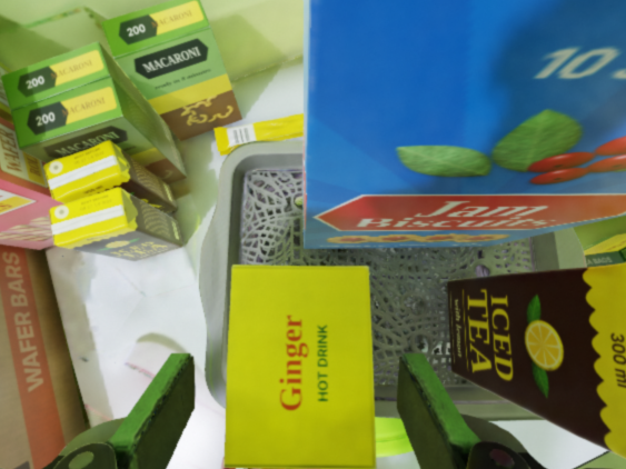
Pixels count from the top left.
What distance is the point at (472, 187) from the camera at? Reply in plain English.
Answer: 9.3 cm.
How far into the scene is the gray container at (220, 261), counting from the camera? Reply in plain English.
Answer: That's 20.9 cm.
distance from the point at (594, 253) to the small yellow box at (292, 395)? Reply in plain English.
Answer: ~33.6 cm
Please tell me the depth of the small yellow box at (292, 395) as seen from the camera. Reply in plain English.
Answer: Its depth is about 10.2 cm.
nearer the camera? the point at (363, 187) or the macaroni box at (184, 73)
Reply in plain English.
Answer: The point at (363, 187) is nearer.
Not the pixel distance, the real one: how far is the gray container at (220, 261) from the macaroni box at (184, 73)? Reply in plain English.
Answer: The distance is about 21.6 cm.
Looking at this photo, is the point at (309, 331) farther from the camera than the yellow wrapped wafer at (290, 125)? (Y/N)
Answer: N
